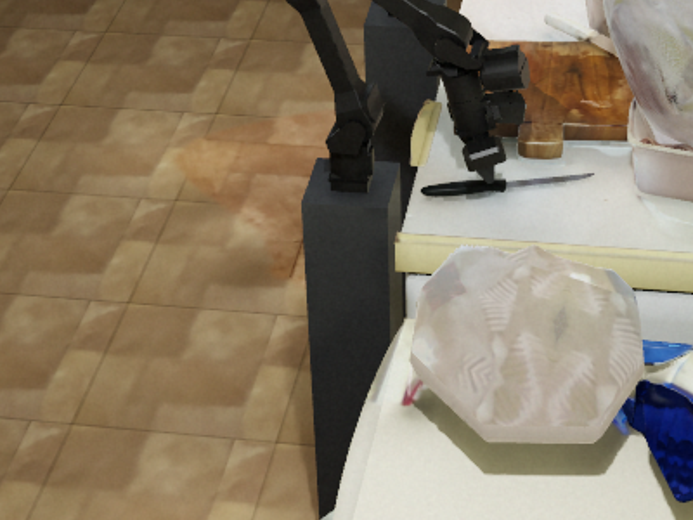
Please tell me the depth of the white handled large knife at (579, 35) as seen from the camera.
10.3 ft
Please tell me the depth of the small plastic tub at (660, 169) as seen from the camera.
9.0 ft
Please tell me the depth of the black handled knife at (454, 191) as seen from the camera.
9.1 ft
